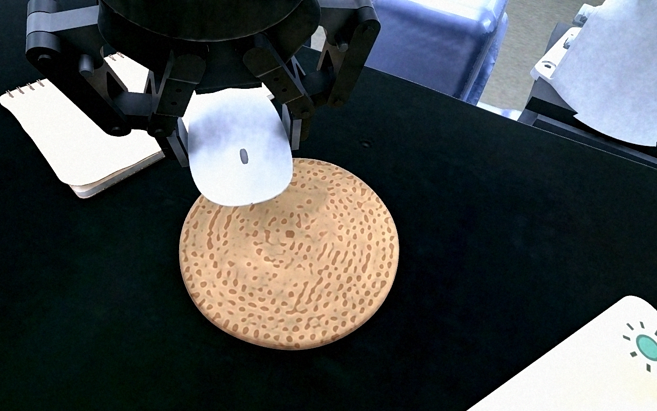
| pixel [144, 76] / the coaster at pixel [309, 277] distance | 26.7 centimeters |
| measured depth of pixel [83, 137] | 30.1 centimeters |
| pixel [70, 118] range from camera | 31.4 centimeters |
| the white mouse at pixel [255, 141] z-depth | 21.5 centimeters |
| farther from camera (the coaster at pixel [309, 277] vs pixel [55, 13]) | the coaster at pixel [309, 277] |
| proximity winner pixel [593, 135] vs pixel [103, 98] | pixel [103, 98] |
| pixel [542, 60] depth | 42.9 centimeters |
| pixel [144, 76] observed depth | 35.9 centimeters |
